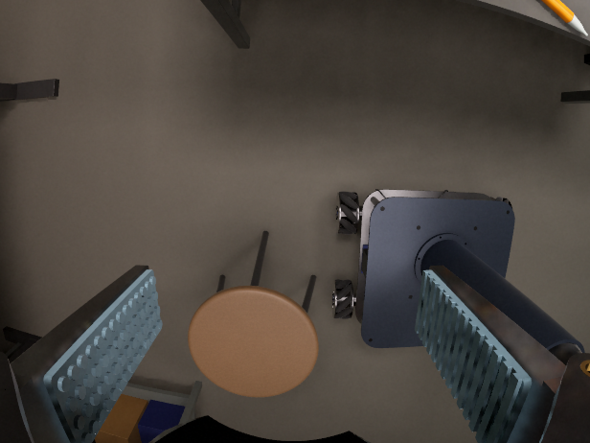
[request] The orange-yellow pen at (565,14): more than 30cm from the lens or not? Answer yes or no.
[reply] yes
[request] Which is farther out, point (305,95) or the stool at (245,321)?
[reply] I think point (305,95).
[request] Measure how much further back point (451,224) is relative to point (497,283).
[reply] Looks like 31.2cm.
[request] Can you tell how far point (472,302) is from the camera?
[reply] 8.3cm from the camera.
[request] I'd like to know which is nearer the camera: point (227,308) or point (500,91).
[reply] I'd say point (227,308).
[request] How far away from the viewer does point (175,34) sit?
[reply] 111.4cm.
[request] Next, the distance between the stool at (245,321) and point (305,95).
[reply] About 75.3cm, straight-line.
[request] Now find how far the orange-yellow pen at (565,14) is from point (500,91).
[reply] Around 82.4cm, point to point.
